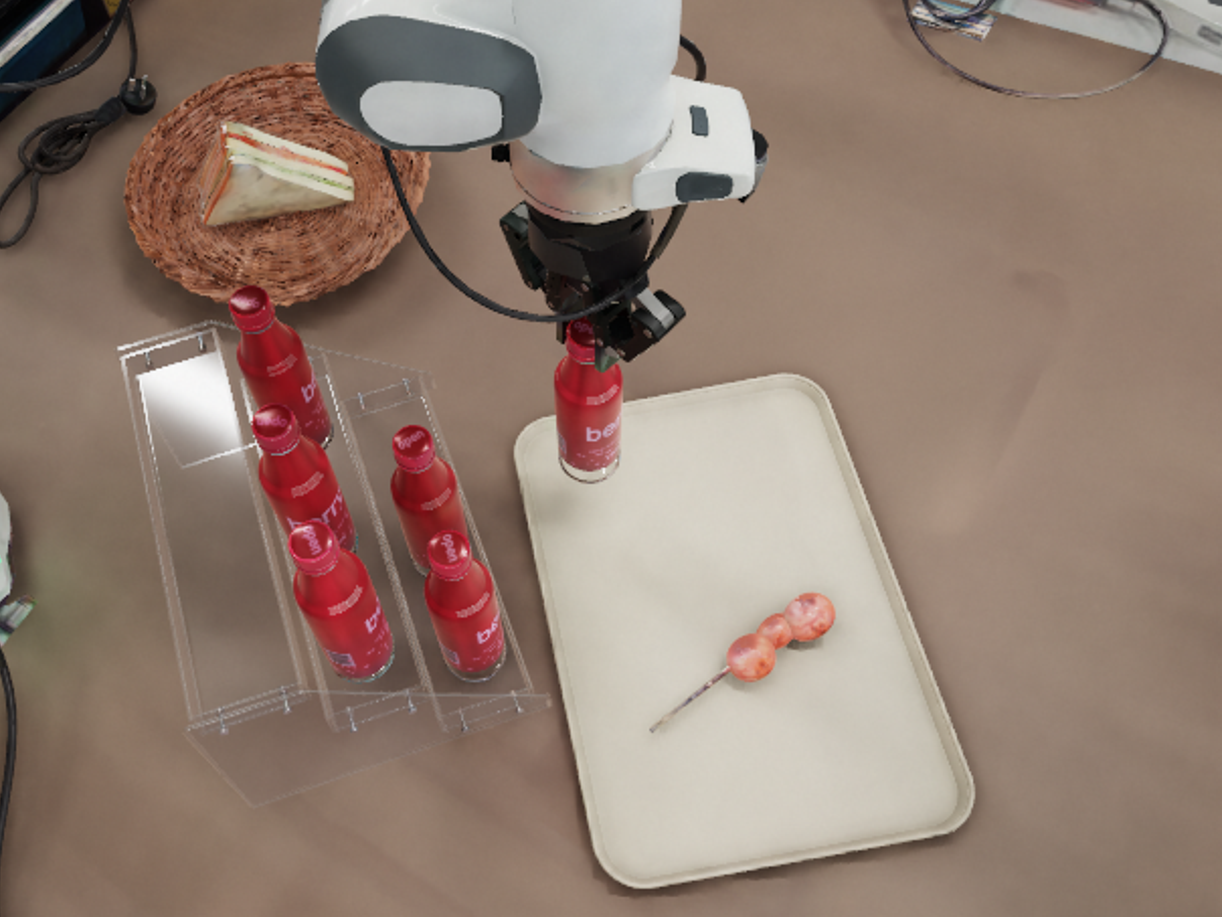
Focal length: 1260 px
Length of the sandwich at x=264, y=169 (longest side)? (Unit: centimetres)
about 13.5 centimeters
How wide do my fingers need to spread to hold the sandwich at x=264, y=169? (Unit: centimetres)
about 8.6 centimeters
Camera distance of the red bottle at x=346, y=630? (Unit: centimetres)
about 81.1 centimeters
